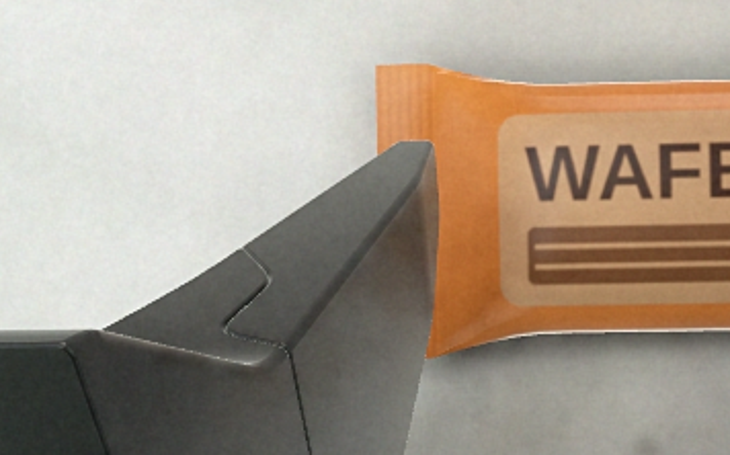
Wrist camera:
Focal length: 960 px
| distance from camera to the spot at pixel (144, 431) | 48 mm |
| the spot at pixel (380, 343) z distance from camera | 86 mm |
| measured depth of the spot at pixel (302, 267) | 77 mm |
| more distant of the spot at pixel (472, 271) / the spot at pixel (294, 447) | the spot at pixel (472, 271) |
| farther item, the spot at pixel (433, 85) vs the spot at pixel (119, 427) | the spot at pixel (433, 85) |
| line length the spot at pixel (119, 427) to the spot at pixel (302, 267) | 33 mm |
